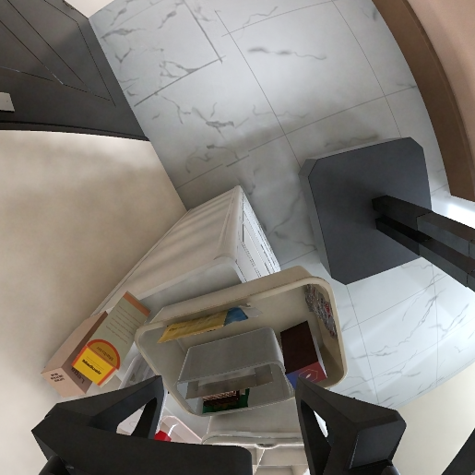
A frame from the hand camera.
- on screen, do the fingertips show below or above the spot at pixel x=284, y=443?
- Above
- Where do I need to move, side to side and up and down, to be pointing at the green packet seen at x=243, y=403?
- Right: 1.1 cm, then down: 15.6 cm
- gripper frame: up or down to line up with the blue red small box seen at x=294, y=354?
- Down
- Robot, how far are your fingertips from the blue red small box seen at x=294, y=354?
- Approx. 20.4 cm
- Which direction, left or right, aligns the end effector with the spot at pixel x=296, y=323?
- Right
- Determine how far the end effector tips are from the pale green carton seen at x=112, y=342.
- Approx. 19.6 cm
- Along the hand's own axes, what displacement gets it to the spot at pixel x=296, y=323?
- Right: 8.9 cm, then down: 5.8 cm, then forward: 22.8 cm
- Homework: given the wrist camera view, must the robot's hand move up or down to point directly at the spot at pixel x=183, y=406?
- Down
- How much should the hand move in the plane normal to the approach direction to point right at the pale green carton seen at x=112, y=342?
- Left: 14.1 cm, then down: 4.6 cm
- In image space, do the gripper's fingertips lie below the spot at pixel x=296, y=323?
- Yes
